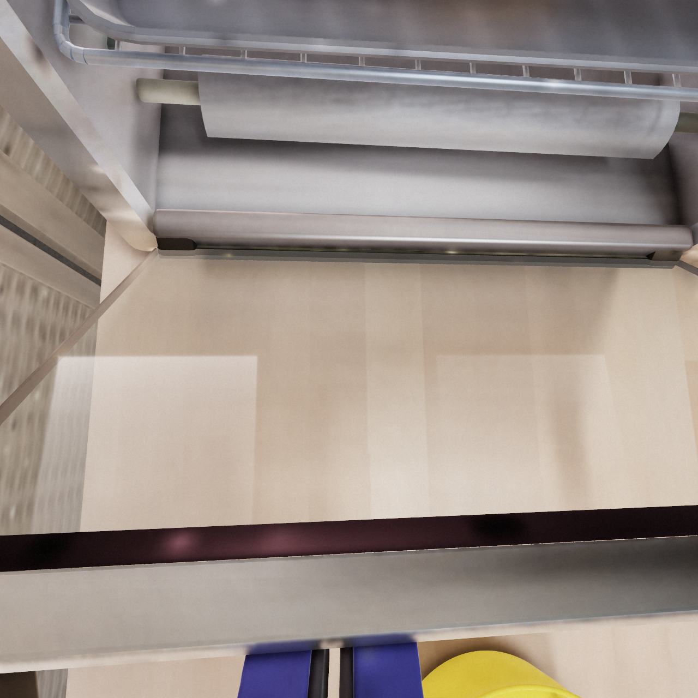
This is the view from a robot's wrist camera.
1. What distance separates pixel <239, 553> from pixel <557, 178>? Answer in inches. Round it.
10 inches
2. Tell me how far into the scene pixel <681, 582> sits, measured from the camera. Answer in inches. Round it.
3 inches
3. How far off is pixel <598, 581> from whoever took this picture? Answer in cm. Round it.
7 centimeters
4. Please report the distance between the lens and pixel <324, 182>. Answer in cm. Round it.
21 centimeters
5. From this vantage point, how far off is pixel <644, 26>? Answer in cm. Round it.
13 centimeters
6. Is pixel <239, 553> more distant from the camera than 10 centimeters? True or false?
false
